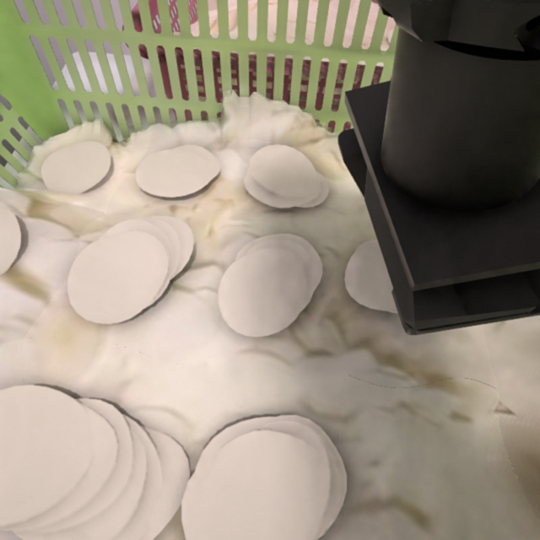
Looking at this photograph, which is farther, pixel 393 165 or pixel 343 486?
pixel 343 486

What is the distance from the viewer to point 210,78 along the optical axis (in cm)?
28.0

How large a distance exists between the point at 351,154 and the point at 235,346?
12.4 cm

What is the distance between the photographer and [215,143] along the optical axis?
31.0 cm

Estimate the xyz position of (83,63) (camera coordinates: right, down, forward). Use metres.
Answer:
(-0.155, -0.171, 0.277)

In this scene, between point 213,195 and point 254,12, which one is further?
point 254,12

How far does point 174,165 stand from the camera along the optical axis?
0.283m

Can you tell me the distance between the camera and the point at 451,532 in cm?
15.9

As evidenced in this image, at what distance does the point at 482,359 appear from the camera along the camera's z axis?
20.6 cm

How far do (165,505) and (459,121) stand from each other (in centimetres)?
18.7

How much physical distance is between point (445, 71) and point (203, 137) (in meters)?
0.261

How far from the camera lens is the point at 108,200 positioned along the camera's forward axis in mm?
269

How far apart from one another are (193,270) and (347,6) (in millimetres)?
216

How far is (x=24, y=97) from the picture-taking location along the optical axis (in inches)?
11.48

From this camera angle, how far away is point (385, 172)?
0.432 ft

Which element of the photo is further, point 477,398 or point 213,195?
point 213,195

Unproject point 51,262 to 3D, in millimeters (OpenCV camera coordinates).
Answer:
(-135, -4, 206)
